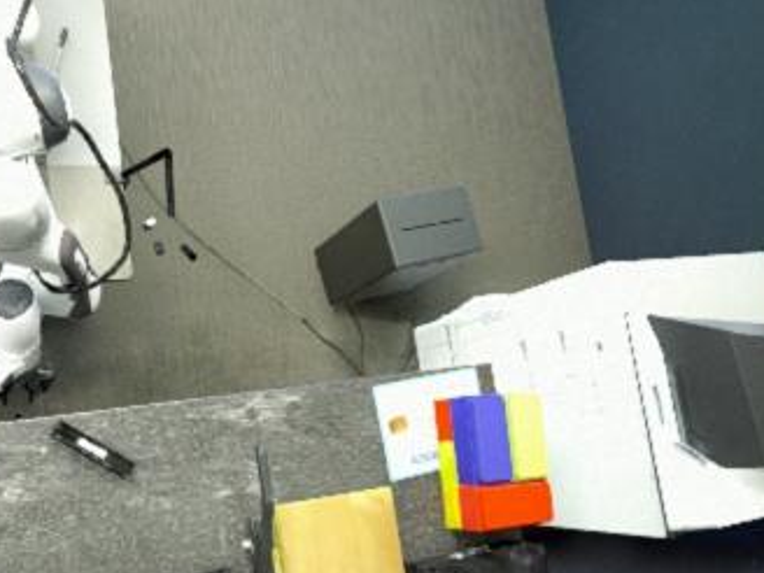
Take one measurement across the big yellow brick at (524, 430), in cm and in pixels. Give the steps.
Real size ≈ 18.8 cm
Edges: (520, 394), (531, 479)
Apparent size = √((531 − 520)² + (479 − 394)²) = 86 px
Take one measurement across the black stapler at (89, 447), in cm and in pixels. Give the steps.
Real size ≈ 16.1 cm
Edges: (55, 428), (130, 471)
Apparent size = √((130 − 55)² + (471 − 428)²) = 86 px
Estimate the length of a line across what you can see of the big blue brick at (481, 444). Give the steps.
Real size ≈ 18.7 cm
Edges: (476, 396), (486, 484)
Apparent size = √((486 − 476)² + (484 − 396)²) = 89 px
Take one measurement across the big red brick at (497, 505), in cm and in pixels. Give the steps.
Real size ≈ 20.6 cm
Edges: (458, 509), (551, 501)
Apparent size = √((551 − 458)² + (509 − 501)²) = 93 px
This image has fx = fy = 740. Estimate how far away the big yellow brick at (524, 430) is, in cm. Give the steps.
Distance = focal length × real size ÷ apparent size = 740 × 18.8 ÷ 86 = 161.8 cm
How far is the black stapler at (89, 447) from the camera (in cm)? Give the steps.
Distance = focal length × real size ÷ apparent size = 740 × 16.1 ÷ 86 = 138.5 cm
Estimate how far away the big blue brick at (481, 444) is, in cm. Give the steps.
Distance = focal length × real size ÷ apparent size = 740 × 18.7 ÷ 89 = 155.5 cm
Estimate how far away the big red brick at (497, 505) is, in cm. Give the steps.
Distance = focal length × real size ÷ apparent size = 740 × 20.6 ÷ 93 = 163.9 cm
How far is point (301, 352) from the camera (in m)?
2.56
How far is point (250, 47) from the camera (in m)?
2.68
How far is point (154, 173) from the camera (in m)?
2.47
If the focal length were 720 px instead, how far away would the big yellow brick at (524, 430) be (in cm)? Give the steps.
Distance = focal length × real size ÷ apparent size = 720 × 18.8 ÷ 86 = 157.4 cm
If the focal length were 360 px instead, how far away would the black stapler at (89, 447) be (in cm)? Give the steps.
Distance = focal length × real size ÷ apparent size = 360 × 16.1 ÷ 86 = 67.4 cm
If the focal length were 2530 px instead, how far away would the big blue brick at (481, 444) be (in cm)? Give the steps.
Distance = focal length × real size ÷ apparent size = 2530 × 18.7 ÷ 89 = 531.6 cm
